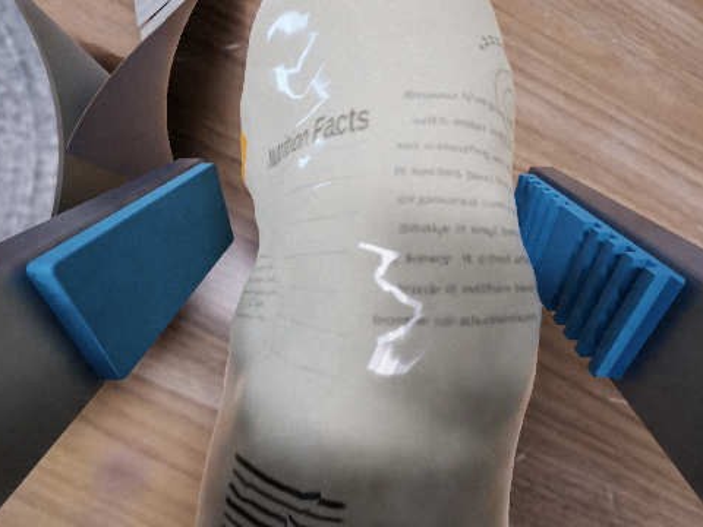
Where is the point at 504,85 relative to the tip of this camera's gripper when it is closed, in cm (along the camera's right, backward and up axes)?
(2.3, 2.9, 1.7)

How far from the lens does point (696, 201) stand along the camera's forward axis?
0.124m

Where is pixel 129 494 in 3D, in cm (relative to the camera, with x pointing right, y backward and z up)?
(-6.9, -10.6, -7.3)

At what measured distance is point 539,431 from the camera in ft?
0.371

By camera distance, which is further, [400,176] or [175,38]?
[175,38]

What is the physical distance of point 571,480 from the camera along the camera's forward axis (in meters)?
0.112

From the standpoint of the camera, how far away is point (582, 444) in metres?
0.113

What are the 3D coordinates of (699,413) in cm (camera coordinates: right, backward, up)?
(4.2, -3.4, -1.8)

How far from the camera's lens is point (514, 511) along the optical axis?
0.110 meters

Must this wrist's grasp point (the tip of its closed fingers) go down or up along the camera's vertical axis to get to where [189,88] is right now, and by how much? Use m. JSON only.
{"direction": "up", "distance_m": 0.048}

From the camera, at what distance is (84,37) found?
0.118 meters

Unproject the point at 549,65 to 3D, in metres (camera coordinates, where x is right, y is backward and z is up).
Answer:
(0.086, -0.126, 0.084)

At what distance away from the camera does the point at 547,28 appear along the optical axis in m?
0.127

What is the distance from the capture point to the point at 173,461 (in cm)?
10.8

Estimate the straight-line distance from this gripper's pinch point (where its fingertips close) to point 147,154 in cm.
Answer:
6.4

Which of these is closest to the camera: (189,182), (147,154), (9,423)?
(9,423)

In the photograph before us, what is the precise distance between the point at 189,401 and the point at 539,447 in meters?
0.127

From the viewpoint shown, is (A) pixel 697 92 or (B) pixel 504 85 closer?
(B) pixel 504 85

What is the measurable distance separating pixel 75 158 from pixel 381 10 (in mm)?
66

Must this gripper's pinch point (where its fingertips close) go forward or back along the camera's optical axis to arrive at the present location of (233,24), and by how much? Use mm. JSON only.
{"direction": "forward", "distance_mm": 38}

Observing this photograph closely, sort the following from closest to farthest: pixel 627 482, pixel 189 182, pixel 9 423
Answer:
1. pixel 9 423
2. pixel 189 182
3. pixel 627 482

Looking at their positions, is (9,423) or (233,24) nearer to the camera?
(9,423)

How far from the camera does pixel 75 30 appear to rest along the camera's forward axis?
11.8 centimetres

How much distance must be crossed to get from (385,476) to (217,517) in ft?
0.103

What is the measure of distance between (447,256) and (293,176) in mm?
29

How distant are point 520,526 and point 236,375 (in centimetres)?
12.1
